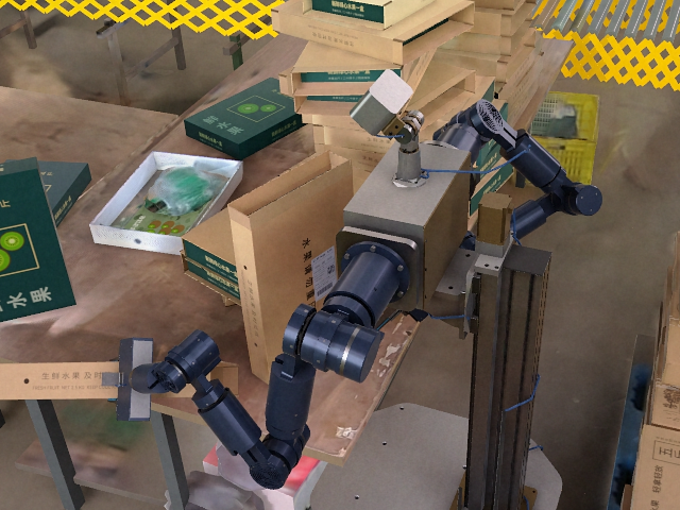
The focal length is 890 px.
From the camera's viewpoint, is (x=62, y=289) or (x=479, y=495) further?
(x=62, y=289)

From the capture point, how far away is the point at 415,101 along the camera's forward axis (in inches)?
100.47

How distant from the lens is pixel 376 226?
168.4 cm

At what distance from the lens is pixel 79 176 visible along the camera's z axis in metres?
2.896

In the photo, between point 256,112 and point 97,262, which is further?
point 256,112

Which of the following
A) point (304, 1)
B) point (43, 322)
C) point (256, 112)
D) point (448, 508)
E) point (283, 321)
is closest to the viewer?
point (283, 321)

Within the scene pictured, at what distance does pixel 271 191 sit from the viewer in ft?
6.531

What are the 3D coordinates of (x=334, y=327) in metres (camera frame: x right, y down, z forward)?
(-0.010, 0.123, 1.498)

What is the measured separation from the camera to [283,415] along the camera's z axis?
5.317 feet

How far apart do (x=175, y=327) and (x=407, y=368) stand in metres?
1.146

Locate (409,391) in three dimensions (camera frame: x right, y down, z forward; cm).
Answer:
(24.7, 48.5, 315.2)

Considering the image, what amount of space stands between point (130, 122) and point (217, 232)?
1188mm

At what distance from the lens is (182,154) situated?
9.766ft

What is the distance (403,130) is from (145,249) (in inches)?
48.16

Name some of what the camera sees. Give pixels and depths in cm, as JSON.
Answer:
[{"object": "stacked box", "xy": [301, 100], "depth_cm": 259.4}, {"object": "tan cardboard packaging", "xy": [41, 380], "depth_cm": 179.9}]

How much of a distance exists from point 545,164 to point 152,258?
3.873 ft

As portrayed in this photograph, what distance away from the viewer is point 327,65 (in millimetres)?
2471

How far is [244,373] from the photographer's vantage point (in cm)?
220.4
